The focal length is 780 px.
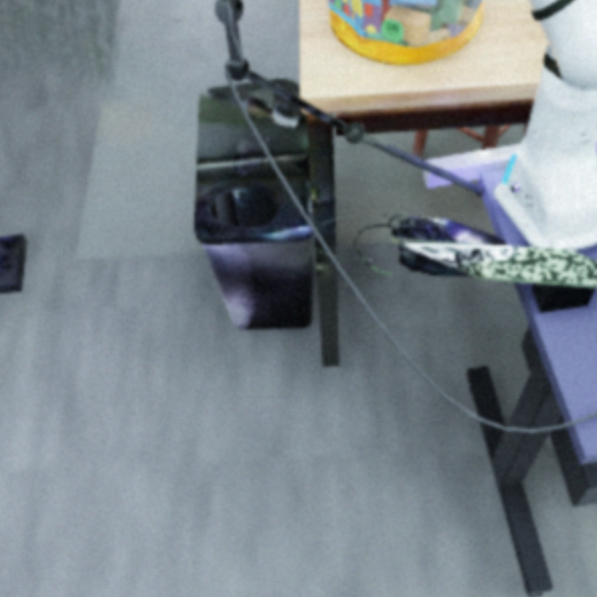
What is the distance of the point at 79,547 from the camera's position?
206.5cm

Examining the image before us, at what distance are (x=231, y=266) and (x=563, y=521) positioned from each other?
3.674ft

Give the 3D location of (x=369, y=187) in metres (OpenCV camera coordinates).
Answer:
(0.238, -0.368, 2.744)

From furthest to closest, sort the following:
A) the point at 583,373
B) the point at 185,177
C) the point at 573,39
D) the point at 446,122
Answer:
the point at 185,177, the point at 446,122, the point at 583,373, the point at 573,39

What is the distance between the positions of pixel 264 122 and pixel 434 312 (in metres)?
0.761

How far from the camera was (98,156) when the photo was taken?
291.6cm

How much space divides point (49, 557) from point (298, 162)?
126.8cm

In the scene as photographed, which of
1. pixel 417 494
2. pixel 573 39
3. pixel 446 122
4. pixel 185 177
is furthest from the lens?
pixel 185 177

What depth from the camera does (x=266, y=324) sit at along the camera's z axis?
2.414m

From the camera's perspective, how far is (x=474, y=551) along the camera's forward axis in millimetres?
1996

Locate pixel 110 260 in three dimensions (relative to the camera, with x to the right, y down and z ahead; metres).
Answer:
(-0.632, -0.125, 2.641)

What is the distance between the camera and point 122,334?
246.5cm

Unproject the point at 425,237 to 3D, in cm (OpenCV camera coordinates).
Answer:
(22.3, -10.3, 141.3)

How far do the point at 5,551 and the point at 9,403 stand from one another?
1.561ft

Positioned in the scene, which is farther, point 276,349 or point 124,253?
point 124,253

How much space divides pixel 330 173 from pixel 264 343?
0.847 metres

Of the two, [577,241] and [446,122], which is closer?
[577,241]

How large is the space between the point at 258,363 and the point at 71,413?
58.7 centimetres

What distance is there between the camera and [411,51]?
4.962 ft

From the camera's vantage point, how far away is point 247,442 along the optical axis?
2221 mm

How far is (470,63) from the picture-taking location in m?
1.531

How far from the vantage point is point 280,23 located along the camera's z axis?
3254 mm

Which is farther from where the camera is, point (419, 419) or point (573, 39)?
point (419, 419)
